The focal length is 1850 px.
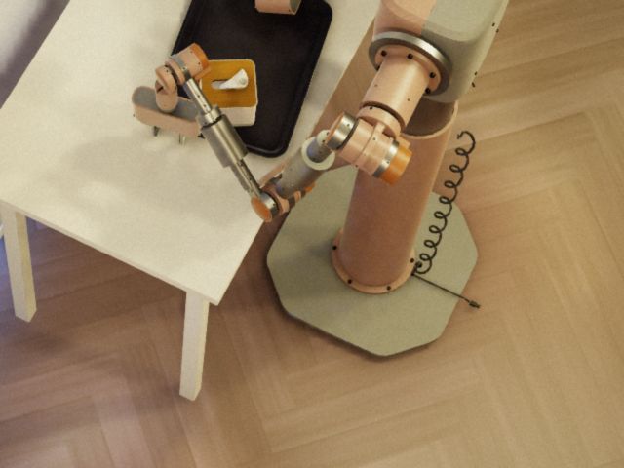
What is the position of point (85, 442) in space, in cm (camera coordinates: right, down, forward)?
(-54.1, 49.7, 440.4)

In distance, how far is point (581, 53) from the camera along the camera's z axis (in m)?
4.997

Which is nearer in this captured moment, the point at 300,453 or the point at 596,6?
the point at 300,453

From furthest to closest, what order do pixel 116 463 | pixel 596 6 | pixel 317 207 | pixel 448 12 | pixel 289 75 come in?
pixel 596 6, pixel 317 207, pixel 116 463, pixel 289 75, pixel 448 12

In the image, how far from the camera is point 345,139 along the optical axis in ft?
10.964

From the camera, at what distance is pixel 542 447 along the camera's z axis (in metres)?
4.501

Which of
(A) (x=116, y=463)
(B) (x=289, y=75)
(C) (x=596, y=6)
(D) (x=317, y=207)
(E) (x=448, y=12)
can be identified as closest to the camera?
(E) (x=448, y=12)

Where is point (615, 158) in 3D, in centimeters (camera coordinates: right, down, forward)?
(80.1, -19.9, 486.6)

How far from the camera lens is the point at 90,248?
15.161ft

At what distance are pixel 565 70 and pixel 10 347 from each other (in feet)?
5.442

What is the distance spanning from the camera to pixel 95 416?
443.3cm

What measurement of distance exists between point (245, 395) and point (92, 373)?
375 millimetres

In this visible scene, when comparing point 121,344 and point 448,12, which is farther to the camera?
point 121,344

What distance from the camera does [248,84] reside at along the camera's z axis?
3.851 m

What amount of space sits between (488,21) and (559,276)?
1.420 metres

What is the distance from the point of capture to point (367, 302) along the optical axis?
4.590m

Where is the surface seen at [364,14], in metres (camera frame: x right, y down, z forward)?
(0.115, -0.483, 4.055)

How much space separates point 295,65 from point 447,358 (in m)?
0.972

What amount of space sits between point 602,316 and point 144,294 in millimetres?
1153

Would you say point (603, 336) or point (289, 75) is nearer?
point (289, 75)

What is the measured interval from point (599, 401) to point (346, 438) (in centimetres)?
64.0

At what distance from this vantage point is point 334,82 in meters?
3.974

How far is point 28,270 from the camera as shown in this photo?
429.3cm
